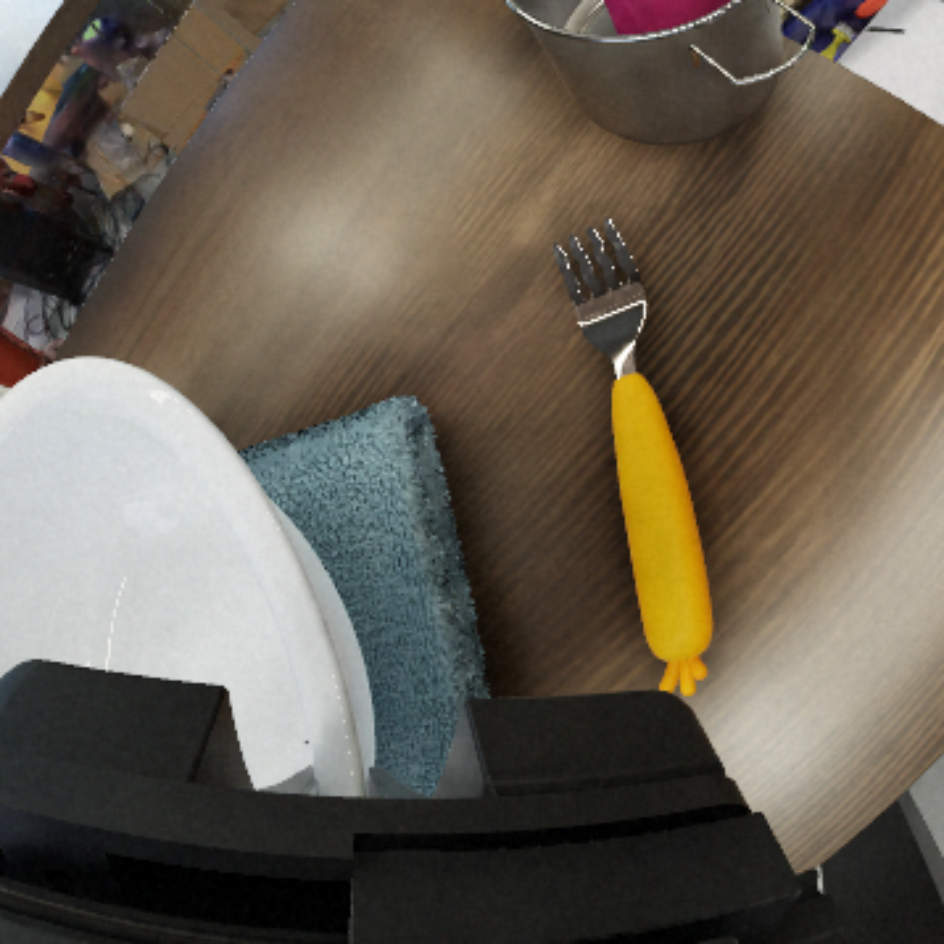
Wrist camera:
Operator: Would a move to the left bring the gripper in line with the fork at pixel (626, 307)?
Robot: No
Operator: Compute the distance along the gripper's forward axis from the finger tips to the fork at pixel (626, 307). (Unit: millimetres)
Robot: About 96 millimetres
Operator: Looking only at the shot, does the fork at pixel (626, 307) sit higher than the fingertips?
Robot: Yes
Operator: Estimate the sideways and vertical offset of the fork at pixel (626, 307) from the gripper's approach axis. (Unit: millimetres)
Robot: Right 90 millimetres, up 96 millimetres
